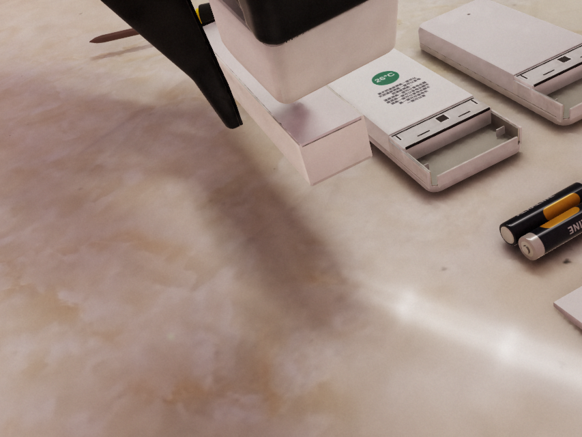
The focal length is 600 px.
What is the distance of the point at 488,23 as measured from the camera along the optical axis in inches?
14.11

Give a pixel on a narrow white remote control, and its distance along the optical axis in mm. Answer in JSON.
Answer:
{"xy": [337, 158], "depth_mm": 231}

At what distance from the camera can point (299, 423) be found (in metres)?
0.21

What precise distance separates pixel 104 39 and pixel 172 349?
0.35 metres

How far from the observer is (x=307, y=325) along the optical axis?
240 mm

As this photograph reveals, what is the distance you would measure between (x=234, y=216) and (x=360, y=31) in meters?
0.19

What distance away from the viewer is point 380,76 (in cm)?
34.2

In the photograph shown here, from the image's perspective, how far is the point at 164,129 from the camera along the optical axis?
394 millimetres

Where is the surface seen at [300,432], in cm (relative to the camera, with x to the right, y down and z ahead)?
(0.3, 7.3, 20.5)

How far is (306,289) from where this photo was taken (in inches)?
10.05

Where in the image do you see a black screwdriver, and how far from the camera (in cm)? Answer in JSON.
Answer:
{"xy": [129, 33], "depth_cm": 50.7}

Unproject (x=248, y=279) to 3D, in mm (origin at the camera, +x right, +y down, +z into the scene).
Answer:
(-19, 27, 269)

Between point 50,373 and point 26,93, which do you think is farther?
point 26,93

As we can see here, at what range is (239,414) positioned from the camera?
0.22 metres

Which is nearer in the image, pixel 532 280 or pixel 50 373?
pixel 532 280

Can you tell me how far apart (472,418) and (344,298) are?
0.238 feet

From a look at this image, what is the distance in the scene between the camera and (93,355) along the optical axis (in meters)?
0.26

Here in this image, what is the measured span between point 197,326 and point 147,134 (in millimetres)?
181

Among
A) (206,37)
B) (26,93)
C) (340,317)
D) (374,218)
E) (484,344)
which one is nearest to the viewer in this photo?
(206,37)
